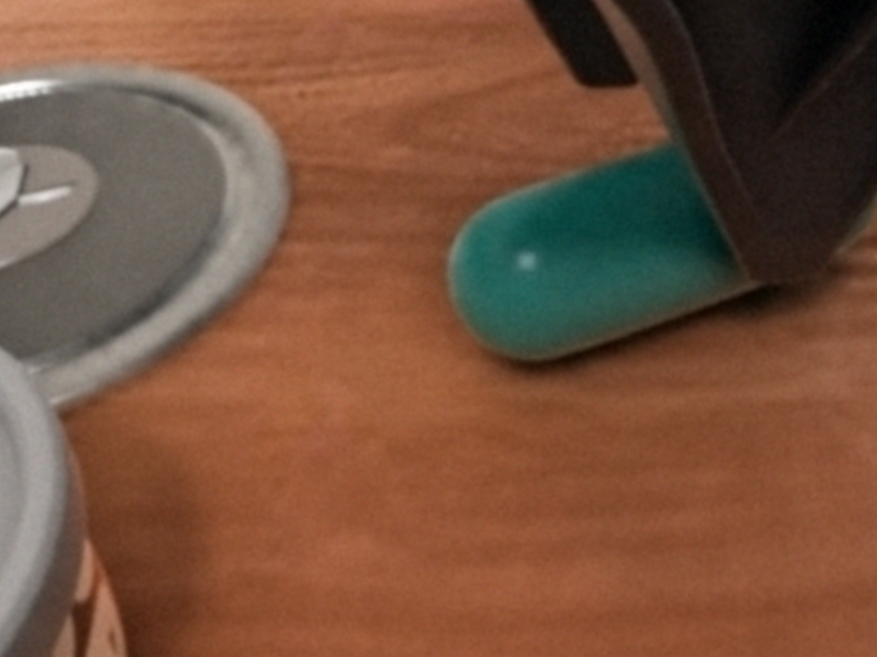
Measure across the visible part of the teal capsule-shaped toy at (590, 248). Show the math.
Actual size ≈ 2.5 cm
Opposite edges: (564, 174), (621, 335)
Apparent size = √((621 - 564)² + (335 - 174)²) = 171 px
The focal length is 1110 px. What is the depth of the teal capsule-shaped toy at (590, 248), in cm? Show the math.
Depth = focal length × actual size / apparent size = 1110 × 2.5 / 171 = 16.2 cm
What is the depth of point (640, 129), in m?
0.21
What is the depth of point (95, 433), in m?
0.16
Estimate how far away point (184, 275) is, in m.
0.18
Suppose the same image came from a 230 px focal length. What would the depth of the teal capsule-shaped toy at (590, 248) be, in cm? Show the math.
Depth = focal length × actual size / apparent size = 230 × 2.5 / 171 = 3.4 cm
